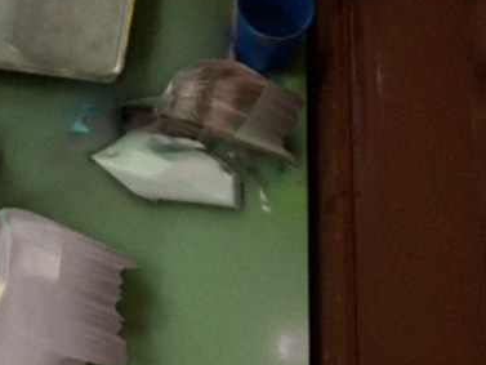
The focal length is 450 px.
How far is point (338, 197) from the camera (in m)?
0.42
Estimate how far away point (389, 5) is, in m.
0.36
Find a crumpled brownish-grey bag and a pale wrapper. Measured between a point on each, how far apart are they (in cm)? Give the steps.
Crumpled brownish-grey bag: pixel (246, 97), depth ≈ 44.3 cm
Pale wrapper: pixel (168, 167), depth ≈ 48.8 cm
Offset across the image ≈ 10.6 cm
Depth offset = 48.8 − 44.3 = 4.5 cm
Total distance = √(offset across the image² + depth offset²) = √(10.6² + 4.5²) = 11.5 cm
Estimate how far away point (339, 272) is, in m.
0.41
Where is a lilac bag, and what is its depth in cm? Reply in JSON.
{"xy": [67, 285], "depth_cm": 40.3}
